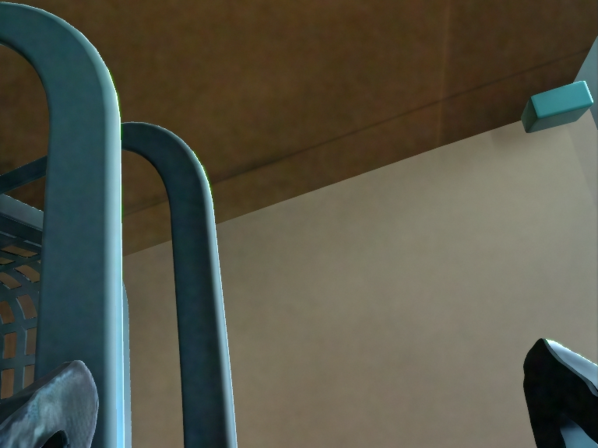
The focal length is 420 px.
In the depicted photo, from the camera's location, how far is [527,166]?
0.48 metres

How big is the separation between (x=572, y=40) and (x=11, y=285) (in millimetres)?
718

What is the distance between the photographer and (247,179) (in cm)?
47.1

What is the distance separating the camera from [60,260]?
11.8 cm

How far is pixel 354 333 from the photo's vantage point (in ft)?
1.61

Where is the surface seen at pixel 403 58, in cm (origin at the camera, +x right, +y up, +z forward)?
(8.7, 13.7, 35.0)

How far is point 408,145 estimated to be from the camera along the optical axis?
0.49 metres

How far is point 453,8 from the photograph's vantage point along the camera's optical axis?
313 millimetres

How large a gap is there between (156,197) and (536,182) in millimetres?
425

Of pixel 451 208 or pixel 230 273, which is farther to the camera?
pixel 230 273

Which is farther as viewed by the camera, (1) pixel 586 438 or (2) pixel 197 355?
(2) pixel 197 355

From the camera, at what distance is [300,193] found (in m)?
0.54

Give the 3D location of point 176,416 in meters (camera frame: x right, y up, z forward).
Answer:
(-0.152, -0.239, 0.523)

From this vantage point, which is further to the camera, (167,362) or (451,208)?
(167,362)

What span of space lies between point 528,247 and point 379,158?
192 mm

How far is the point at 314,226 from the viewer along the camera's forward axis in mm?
527

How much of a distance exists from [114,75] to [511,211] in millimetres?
421
